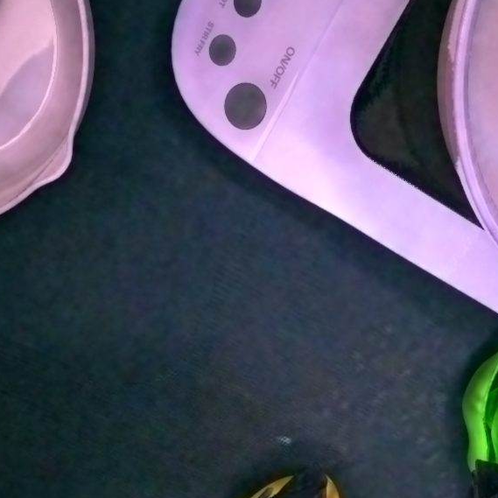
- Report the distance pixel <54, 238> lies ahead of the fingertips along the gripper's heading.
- Roughly 122 millimeters.
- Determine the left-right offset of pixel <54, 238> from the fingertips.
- Left 111 millimeters.
